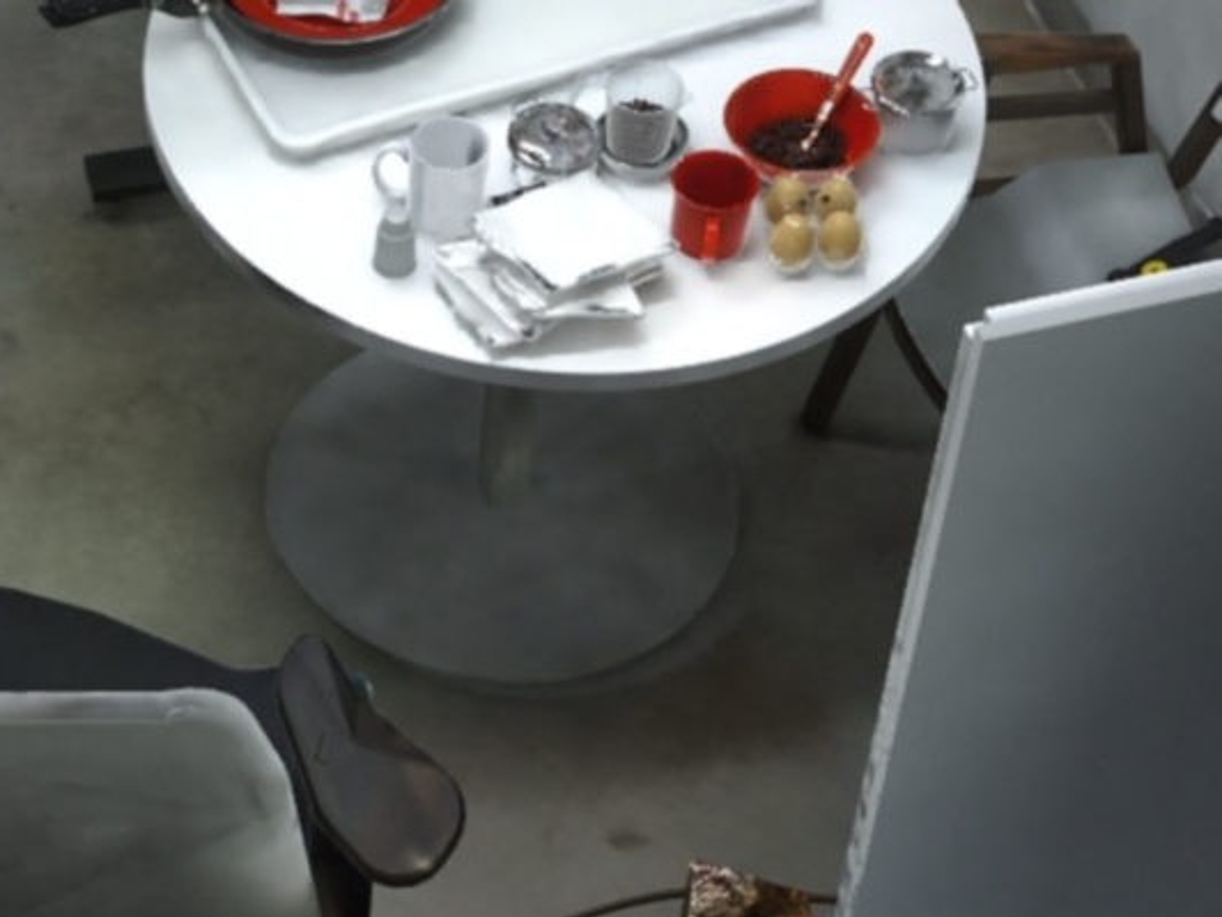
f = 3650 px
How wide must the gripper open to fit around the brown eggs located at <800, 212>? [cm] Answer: 10 centimetres
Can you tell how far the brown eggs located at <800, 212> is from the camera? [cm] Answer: 371 centimetres
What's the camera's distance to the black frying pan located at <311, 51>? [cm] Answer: 389 centimetres
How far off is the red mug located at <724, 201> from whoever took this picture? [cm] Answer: 379 centimetres
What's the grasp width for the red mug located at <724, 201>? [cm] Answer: 8 centimetres
